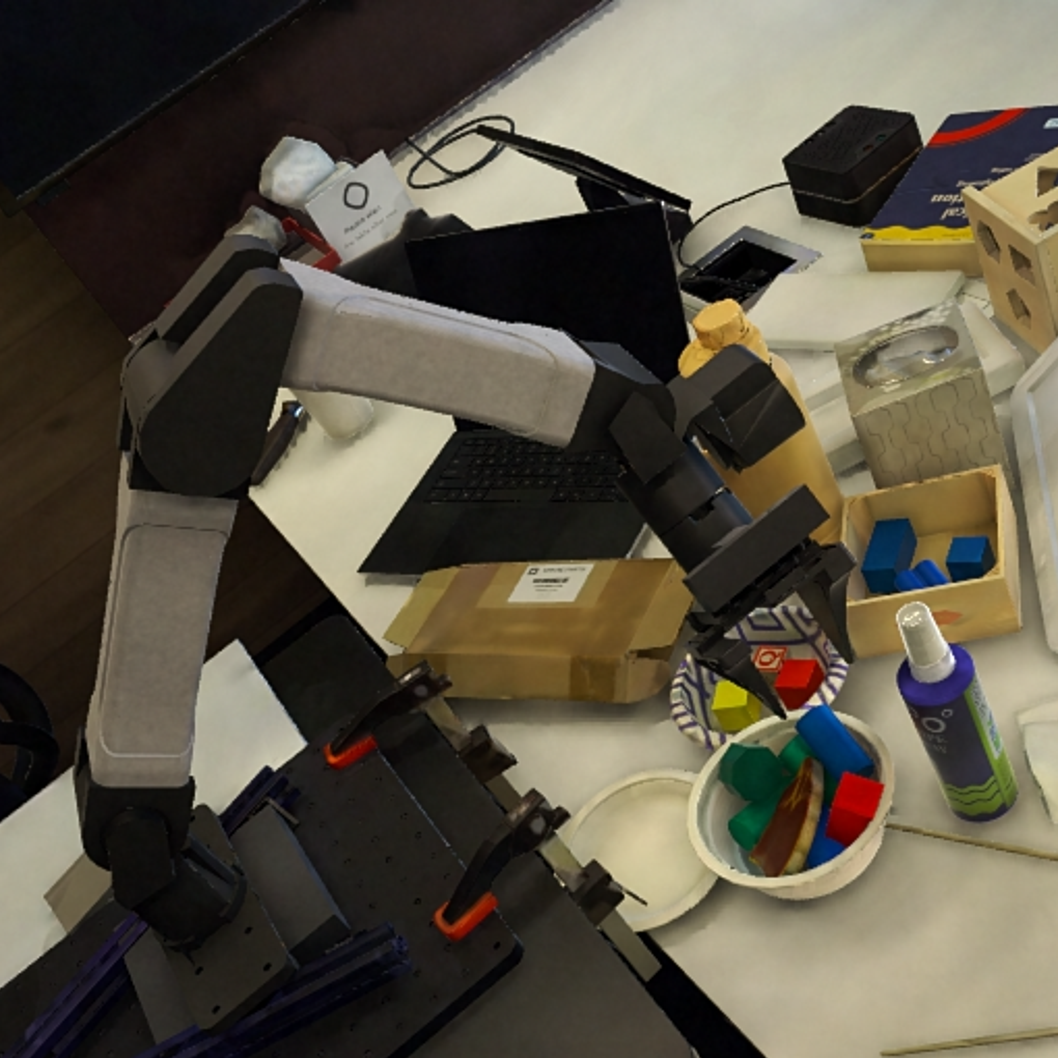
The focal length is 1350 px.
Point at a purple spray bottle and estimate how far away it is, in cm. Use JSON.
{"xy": [978, 772], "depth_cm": 90.1}
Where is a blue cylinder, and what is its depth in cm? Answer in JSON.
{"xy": [849, 760], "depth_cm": 94.3}
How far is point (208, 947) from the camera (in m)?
0.887
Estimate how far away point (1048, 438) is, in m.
1.132
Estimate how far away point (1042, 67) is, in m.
1.604
